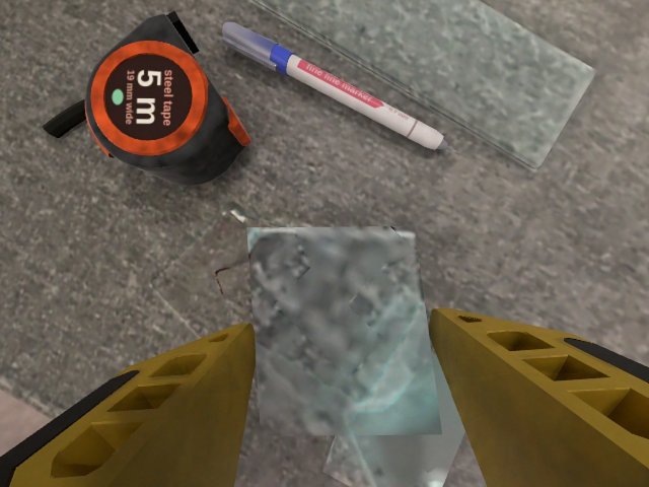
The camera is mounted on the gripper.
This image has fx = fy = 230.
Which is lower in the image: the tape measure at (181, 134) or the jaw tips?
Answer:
In the image, the jaw tips appear lower than the tape measure at (181, 134).
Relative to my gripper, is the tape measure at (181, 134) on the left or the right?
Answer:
From the hand's current position, the tape measure at (181, 134) is to the left.
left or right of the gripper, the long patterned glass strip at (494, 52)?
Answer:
To center on the long patterned glass strip at (494, 52), the arm must translate right.
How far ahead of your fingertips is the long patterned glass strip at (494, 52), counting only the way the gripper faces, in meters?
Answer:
In the pointing direction, the distance still to close between the jaws and the long patterned glass strip at (494, 52) is 0.101 meters.
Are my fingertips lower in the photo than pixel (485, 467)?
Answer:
No.
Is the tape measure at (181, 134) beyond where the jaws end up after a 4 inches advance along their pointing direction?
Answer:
no
